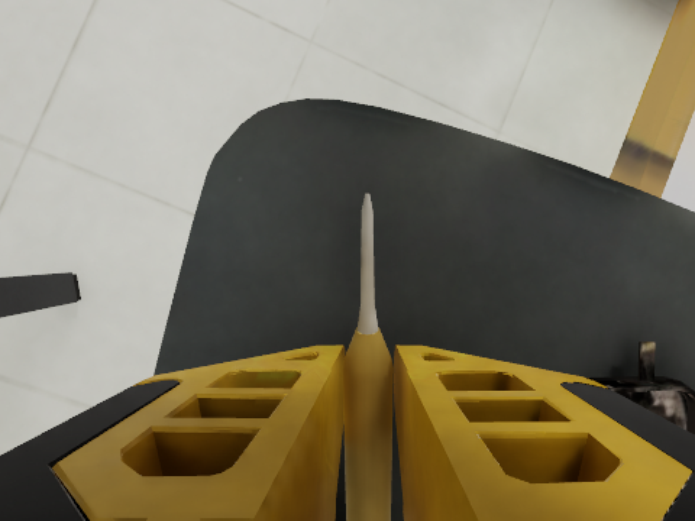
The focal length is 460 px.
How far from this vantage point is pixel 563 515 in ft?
0.101

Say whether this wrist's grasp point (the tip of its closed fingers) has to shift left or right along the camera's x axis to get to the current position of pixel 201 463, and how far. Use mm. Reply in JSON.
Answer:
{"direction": "left", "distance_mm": 19}

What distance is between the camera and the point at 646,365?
12.2 centimetres

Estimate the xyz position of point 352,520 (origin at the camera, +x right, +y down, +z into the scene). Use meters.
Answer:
(0.001, 0.054, 0.095)

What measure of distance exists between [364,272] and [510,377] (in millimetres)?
29

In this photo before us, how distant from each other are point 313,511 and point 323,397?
0.014m

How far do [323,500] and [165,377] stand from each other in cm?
2.8

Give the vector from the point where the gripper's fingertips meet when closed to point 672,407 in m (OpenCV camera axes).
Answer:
(0.086, 0.019, 0.031)

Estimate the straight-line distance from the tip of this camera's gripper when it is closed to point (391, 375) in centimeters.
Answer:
0.8

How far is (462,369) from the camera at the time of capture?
2.72 inches

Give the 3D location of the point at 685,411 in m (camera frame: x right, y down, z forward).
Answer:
(0.094, 0.042, 0.124)

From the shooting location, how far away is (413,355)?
7.9 centimetres

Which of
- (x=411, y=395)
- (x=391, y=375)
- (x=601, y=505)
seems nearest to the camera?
(x=601, y=505)

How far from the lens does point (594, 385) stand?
0.197 ft

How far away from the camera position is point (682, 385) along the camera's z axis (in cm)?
12.1

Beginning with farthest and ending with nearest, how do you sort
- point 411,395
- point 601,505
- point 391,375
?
point 391,375 → point 411,395 → point 601,505

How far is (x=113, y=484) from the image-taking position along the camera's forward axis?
36mm

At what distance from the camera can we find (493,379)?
69mm

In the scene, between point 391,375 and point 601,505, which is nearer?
point 601,505

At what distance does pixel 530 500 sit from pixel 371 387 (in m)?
0.052

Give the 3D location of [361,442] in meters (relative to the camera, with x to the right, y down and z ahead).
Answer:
(0.003, 0.034, 0.087)

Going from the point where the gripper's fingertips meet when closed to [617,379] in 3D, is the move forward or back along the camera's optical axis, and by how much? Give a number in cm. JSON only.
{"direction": "forward", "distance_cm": 2.9}

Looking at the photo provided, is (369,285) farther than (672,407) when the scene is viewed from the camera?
No

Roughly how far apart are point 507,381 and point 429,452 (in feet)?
0.075

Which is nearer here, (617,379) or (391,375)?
(391,375)

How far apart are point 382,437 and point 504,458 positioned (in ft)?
0.147

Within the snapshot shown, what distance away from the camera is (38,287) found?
22.65 inches
